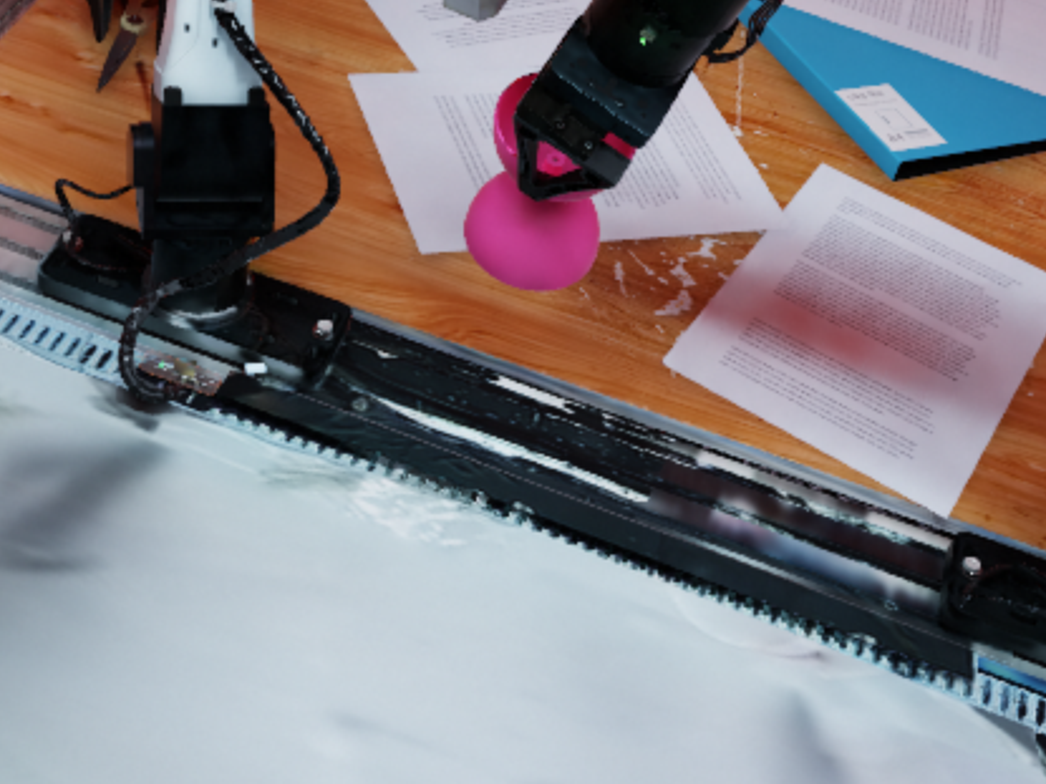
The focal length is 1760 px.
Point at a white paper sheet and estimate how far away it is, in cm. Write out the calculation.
Position in the image: (903, 361)
Edge pixels: (743, 257), (1010, 402)
Span in the image = sqrt((1010 - 743)^2 + (402 - 257)^2) = 304 px
Actual span: about 21.1 cm
Distance = focal length * actual span / span in the image = 1760 * 21.1 / 304 = 122.2 cm
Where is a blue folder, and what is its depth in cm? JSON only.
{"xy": [966, 117], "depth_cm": 145.4}
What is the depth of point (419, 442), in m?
1.11
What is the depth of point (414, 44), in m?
1.44
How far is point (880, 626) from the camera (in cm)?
106.0
